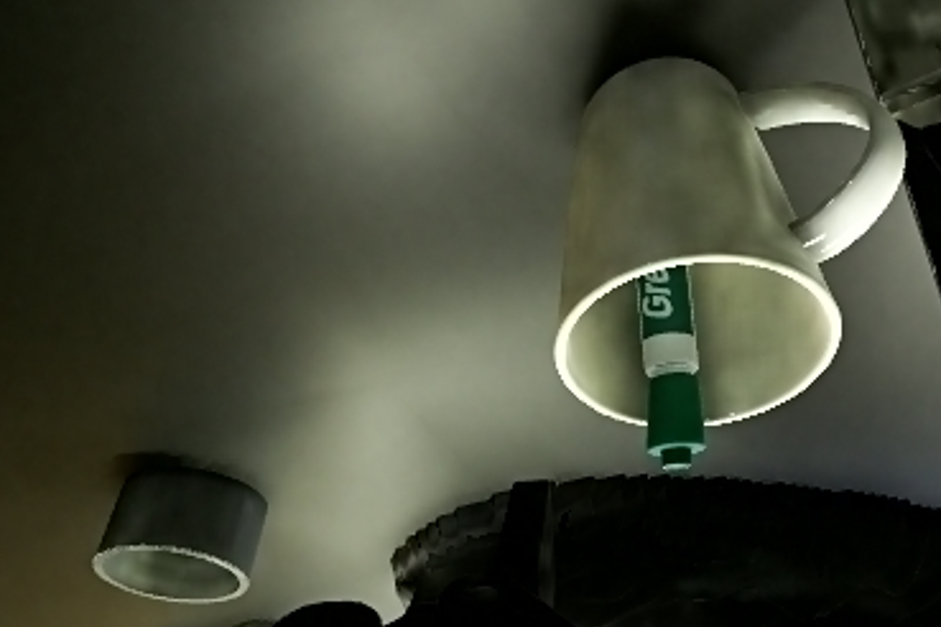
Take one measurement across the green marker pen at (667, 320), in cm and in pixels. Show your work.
Actual size ≈ 1.7 cm
Endpoints: (640, 323), (693, 318)
Apparent size = √((693 − 640)² + (323 − 318)²) = 53 px
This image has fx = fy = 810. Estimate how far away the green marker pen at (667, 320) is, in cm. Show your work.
Distance = focal length × actual size ÷ apparent size = 810 × 1.7 ÷ 53 = 26.0 cm
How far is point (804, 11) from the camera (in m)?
0.273
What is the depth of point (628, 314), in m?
0.284
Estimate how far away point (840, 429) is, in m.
0.483
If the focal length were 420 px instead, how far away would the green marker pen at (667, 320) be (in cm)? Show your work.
Distance = focal length × actual size ÷ apparent size = 420 × 1.7 ÷ 53 = 13.5 cm
